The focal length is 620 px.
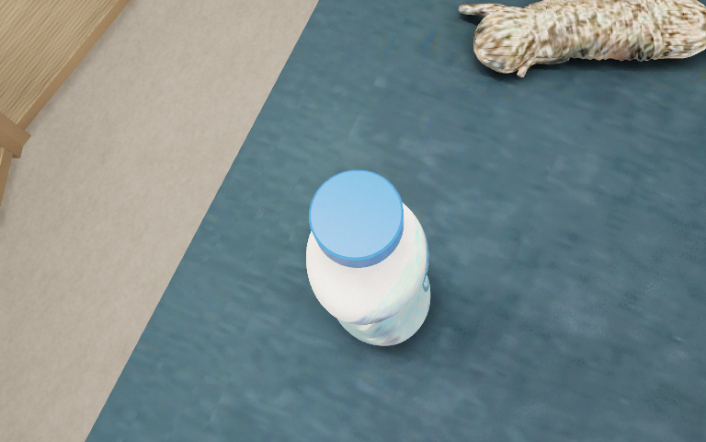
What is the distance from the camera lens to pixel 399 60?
19.07 inches

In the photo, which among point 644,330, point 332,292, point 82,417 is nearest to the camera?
point 332,292

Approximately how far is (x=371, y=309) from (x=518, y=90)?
25.2 cm

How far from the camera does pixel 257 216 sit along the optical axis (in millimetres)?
455

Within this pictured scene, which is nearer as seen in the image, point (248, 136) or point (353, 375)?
point (353, 375)

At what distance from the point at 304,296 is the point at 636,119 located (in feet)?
0.894

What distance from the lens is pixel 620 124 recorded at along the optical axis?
1.483ft

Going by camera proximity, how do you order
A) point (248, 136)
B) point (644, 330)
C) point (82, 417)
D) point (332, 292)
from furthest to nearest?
1. point (82, 417)
2. point (248, 136)
3. point (644, 330)
4. point (332, 292)

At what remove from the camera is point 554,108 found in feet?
1.511

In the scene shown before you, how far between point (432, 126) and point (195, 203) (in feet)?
2.931

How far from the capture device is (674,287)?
413 millimetres

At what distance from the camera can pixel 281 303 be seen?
433mm

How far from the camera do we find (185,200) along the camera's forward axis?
1275 millimetres

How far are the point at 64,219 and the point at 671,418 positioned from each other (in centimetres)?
120.6

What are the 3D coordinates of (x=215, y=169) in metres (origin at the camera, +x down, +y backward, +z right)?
(-0.106, -1.290, -0.286)

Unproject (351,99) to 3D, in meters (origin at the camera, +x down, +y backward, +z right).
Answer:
(-0.093, -0.477, -0.001)

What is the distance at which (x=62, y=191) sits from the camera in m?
1.305

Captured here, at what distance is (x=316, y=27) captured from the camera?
500 millimetres

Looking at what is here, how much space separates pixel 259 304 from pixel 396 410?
118 millimetres

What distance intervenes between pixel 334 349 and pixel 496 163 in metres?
0.177

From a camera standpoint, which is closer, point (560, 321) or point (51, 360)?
point (560, 321)

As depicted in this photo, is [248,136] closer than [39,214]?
Yes

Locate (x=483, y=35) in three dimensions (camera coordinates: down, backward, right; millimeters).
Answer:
(-134, -449, 95)
